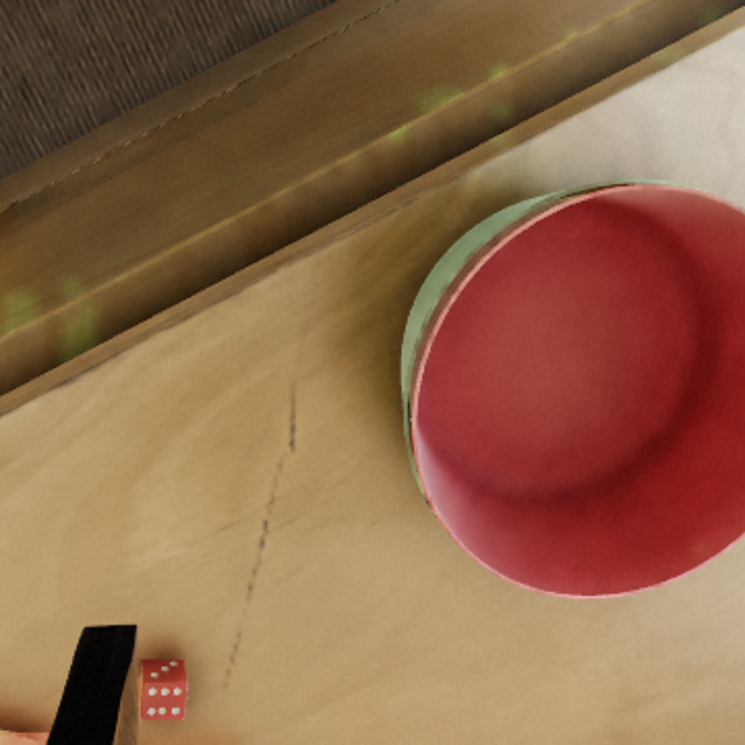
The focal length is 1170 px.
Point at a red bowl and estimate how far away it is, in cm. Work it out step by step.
Pixel: (673, 267)
Endpoints: (580, 194), (659, 587)
Apparent size = √((659 − 580)² + (587 − 194)²) = 401 px
Physical size ≈ 11.7 cm
Distance = focal length × physical size ÷ apparent size = 1170 × 11.7 ÷ 401 = 34.1 cm
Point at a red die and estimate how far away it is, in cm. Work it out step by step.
Pixel: (162, 698)
Endpoints: (163, 660), (163, 719)
Apparent size = 719 − 660 = 59 px
Physical size ≈ 1.8 cm
Distance = focal length × physical size ÷ apparent size = 1170 × 1.8 ÷ 59 = 35.7 cm
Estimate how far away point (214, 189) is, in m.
0.440
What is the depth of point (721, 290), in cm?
35.0
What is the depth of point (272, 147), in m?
0.458
